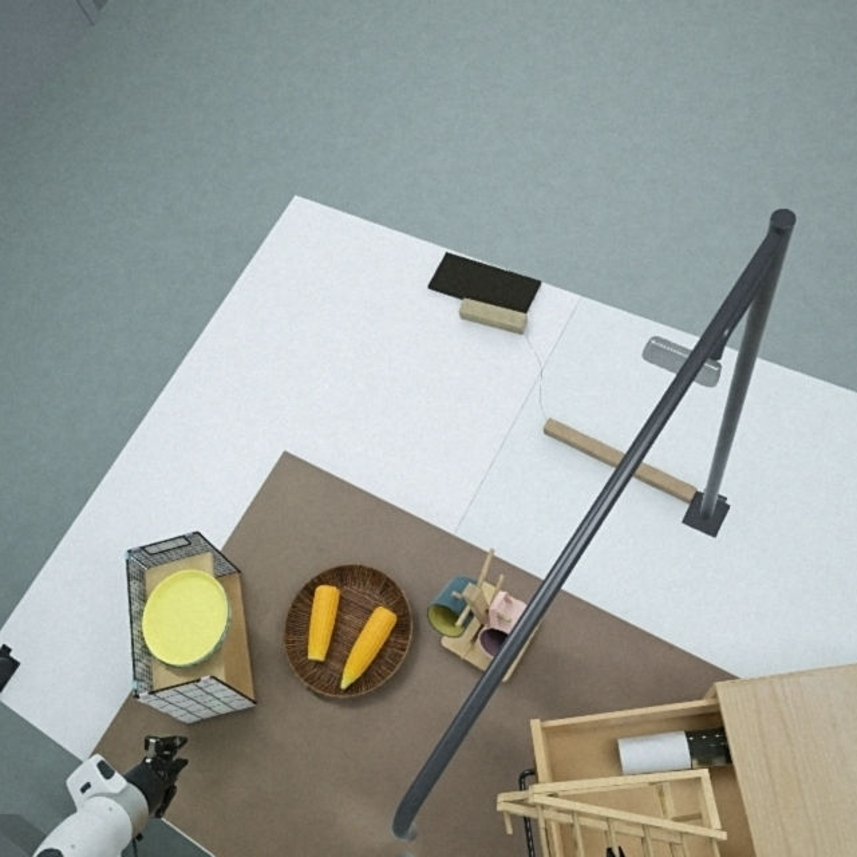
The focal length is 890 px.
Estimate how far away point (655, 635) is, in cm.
178.5
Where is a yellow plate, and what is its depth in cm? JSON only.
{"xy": [192, 611], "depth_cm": 177.9}
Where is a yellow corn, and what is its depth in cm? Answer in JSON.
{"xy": [378, 630], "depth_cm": 182.8}
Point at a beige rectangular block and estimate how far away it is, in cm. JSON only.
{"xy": [482, 314], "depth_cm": 212.1}
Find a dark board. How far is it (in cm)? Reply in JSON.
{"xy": [509, 293], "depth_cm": 215.8}
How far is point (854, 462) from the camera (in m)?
1.858
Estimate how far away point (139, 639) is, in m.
1.774
